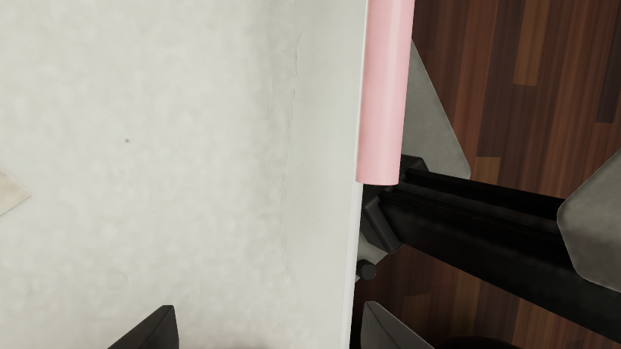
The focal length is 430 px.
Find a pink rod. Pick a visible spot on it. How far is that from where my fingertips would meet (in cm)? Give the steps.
Where the fingertips would meet: at (270, 321), depth ≈ 11.5 cm
Pink rod: at (371, 162), depth ≈ 16.3 cm
Ahead = object depth − fingertip depth = 16.3 − 11.5 = 4.8 cm
Right of the fingertips ≈ 3.5 cm
Down from the fingertips ≈ -4.8 cm
Distance = √(ahead² + right² + down²) = √(4.8² + 3.5² + (-4.8)²) = 7.6 cm
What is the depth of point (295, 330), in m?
0.31
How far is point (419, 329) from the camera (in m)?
1.30
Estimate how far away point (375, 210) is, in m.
0.81
